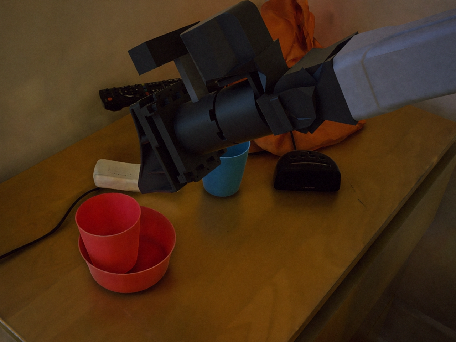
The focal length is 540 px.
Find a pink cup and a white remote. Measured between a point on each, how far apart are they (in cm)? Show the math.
Pink cup: pixel (113, 218), depth ≈ 68.8 cm
White remote: pixel (119, 182), depth ≈ 78.6 cm
Gap across the image ≈ 4.6 cm
Depth gap = 78.6 - 68.8 = 9.8 cm
Total distance = sqrt(gap across the image^2 + depth gap^2) = sqrt(4.6^2 + 9.8^2) = 10.8 cm
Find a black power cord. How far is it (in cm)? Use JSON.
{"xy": [13, 251], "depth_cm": 69.3}
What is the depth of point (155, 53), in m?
0.49
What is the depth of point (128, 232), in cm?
62.0
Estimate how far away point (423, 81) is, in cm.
38.9
